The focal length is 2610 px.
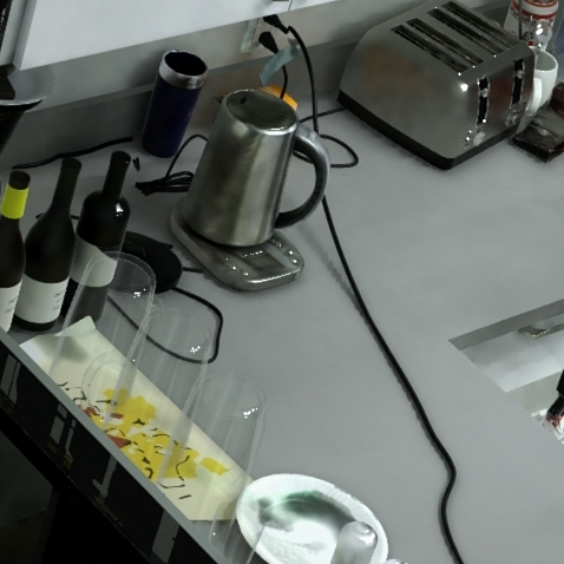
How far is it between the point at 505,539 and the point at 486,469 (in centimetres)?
16.0

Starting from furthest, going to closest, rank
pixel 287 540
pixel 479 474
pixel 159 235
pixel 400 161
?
pixel 400 161 > pixel 159 235 > pixel 479 474 > pixel 287 540

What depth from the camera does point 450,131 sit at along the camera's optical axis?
4670 mm

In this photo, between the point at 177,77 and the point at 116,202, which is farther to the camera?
the point at 177,77

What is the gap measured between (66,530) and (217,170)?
71.9 cm

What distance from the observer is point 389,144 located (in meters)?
4.75

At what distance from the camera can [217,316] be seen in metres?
4.19

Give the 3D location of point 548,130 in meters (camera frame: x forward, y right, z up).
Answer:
(4.883, 0.499, 0.285)

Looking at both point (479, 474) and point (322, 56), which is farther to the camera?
point (322, 56)

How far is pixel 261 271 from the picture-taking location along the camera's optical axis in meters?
4.28

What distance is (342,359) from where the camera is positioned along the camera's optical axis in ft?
13.75

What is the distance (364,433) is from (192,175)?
64.6 cm

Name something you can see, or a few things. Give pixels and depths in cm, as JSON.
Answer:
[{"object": "silver toaster", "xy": [443, 74], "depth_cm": 464.4}, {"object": "silver electric kettle", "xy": [231, 202], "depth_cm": 425.8}]

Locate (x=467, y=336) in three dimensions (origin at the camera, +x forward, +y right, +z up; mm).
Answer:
(4348, 310, -92)

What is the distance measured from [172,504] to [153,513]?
0.03m

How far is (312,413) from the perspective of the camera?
13.312 ft

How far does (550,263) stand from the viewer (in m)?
4.57

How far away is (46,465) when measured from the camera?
12.543ft
